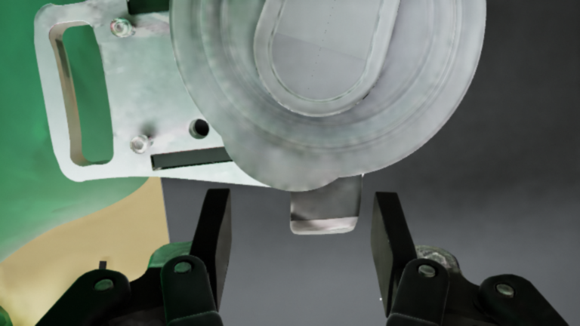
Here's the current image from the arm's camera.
Please state the horizontal and vertical adjustment that aligns the gripper's axis with the bolt at (123, 30).
1: 5 inches to the right / 0 inches up
2: 5 inches to the left / 0 inches up
=> 2: 5 inches to the left / 0 inches up
gripper has to go left to reach the spot at pixel (21, 104)?
1: No
2: Yes
=> 2: Yes
how far sideways is the spot at pixel (512, 231) from the tool tip
1: 7 inches to the right
2: 7 inches to the left
=> 1: 7 inches to the right
